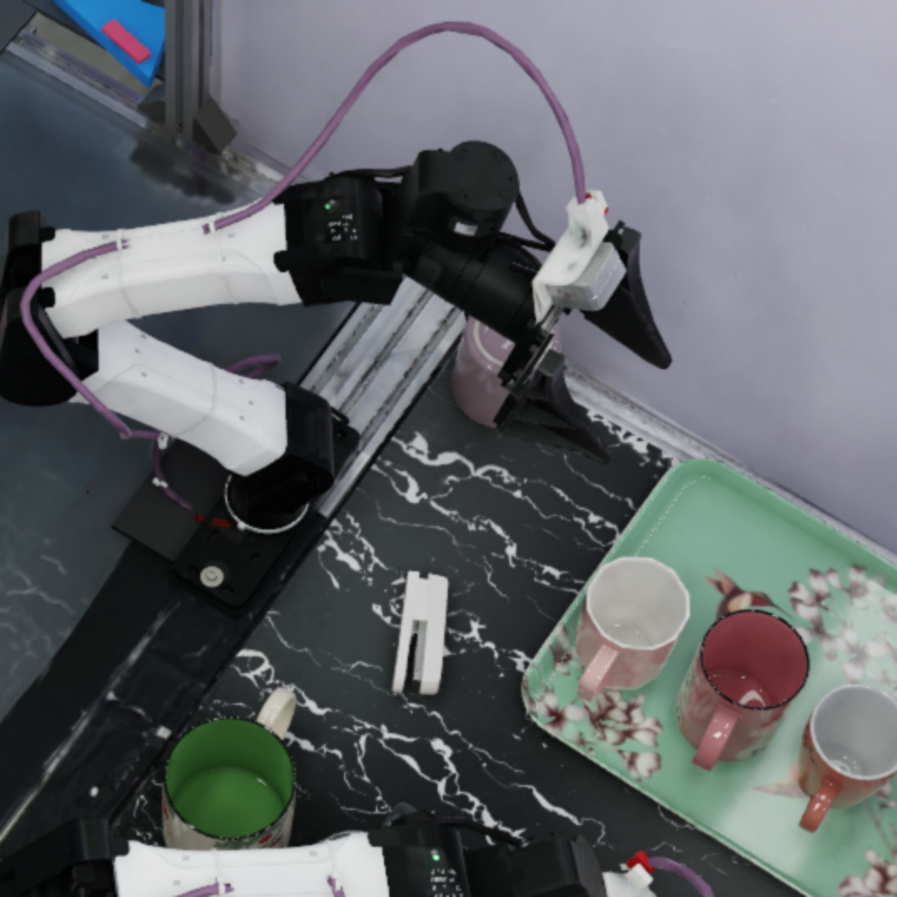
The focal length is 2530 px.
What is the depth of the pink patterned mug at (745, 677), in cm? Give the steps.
Physical span ≈ 13.7 cm
Endpoints: (700, 768), (776, 616)
Apparent span = √((776 − 700)² + (768 − 616)²) = 170 px
Depth = focal length × physical span / apparent span = 2530 × 13.7 / 170 = 203.9 cm
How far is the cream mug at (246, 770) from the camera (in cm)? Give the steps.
Physical span ≈ 10.0 cm
Endpoints: (164, 770), (295, 770)
Apparent span = 295 − 164 = 131 px
Depth = focal length × physical span / apparent span = 2530 × 10.0 / 131 = 193.1 cm
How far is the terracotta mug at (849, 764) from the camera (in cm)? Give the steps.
Physical span ≈ 8.3 cm
Endpoints: (813, 710), (870, 795)
Apparent span = √((870 − 813)² + (795 − 710)²) = 102 px
Depth = focal length × physical span / apparent span = 2530 × 8.3 / 102 = 205.9 cm
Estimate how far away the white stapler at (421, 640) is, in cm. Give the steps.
Physical span ≈ 10.0 cm
Endpoints: (415, 687), (430, 573)
Apparent span = √((430 − 415)² + (687 − 573)²) = 115 px
Depth = focal length × physical span / apparent span = 2530 × 10.0 / 115 = 220.0 cm
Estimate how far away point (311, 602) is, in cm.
211.7
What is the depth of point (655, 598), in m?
2.065
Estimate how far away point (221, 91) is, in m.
2.272
